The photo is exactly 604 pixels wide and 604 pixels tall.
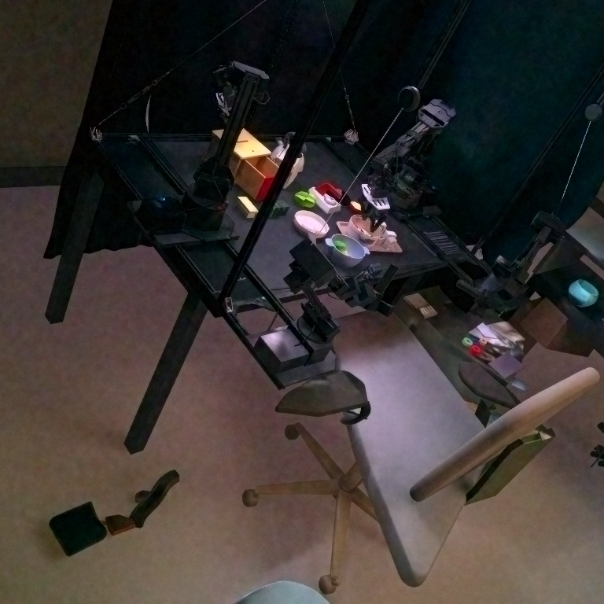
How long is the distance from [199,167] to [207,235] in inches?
7.40

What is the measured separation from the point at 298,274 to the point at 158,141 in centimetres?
103.1

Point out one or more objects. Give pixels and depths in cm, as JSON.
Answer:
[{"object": "light blue tub", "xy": [588, 297], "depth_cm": 263.7}, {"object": "purple rectangular slab", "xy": [502, 365], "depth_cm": 255.9}, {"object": "blue pot", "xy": [344, 261], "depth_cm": 215.5}]

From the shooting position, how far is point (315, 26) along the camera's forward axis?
238.8 centimetres

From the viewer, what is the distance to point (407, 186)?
2582mm

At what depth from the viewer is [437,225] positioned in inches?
106.09

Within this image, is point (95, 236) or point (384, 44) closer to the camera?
point (95, 236)

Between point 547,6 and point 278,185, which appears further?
point 547,6

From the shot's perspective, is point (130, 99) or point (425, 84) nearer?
point (130, 99)

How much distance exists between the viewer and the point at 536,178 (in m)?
2.430

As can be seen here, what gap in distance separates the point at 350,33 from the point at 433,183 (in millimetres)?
1510

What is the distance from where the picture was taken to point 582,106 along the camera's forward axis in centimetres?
229.3

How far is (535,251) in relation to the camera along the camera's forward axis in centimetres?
213.6

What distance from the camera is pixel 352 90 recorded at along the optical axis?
2758 millimetres

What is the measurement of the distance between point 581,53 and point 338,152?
3.089 ft

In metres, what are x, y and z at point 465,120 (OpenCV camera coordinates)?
(0.624, -0.689, 2.670)

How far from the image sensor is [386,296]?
9.915ft

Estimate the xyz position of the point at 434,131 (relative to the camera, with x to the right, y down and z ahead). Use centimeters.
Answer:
(43.1, -55.4, 228.4)
